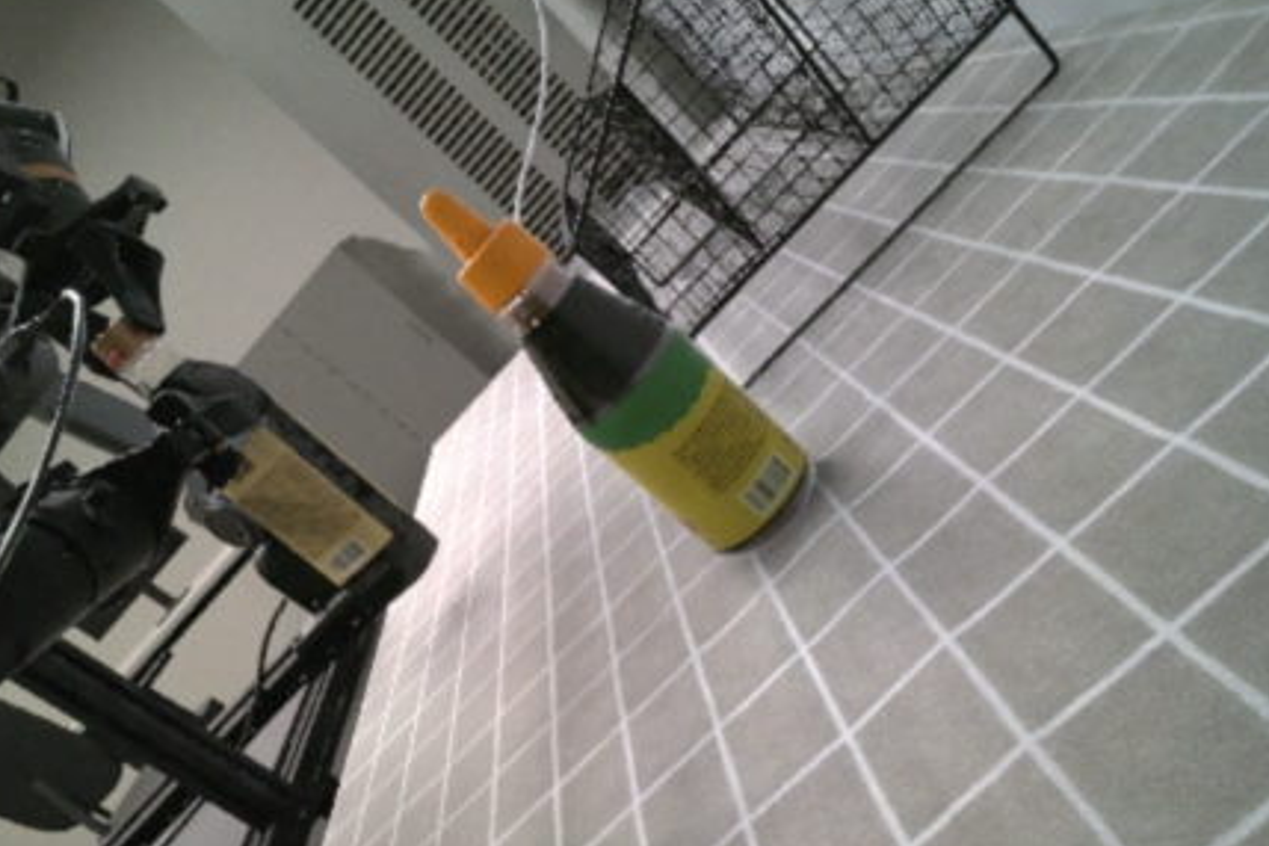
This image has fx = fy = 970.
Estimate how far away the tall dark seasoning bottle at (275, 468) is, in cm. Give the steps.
Physical size ≈ 6.7 cm
Endpoints: (241, 508), (309, 429)
Size in the image = √((309 - 241)² + (508 - 429)²) = 104 px
Depth = focal length · physical size / size in the image = 970 · 6.7 / 104 = 62.5 cm
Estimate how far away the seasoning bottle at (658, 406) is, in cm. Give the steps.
Physical size ≈ 13.4 cm
Endpoints: (521, 287), (791, 523)
Size in the image = √((791 - 521)² + (523 - 287)²) = 359 px
Depth = focal length · physical size / size in the image = 970 · 13.4 / 359 = 36.2 cm
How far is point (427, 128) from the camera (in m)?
1.279
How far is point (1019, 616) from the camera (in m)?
0.252
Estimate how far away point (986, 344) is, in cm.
35.6
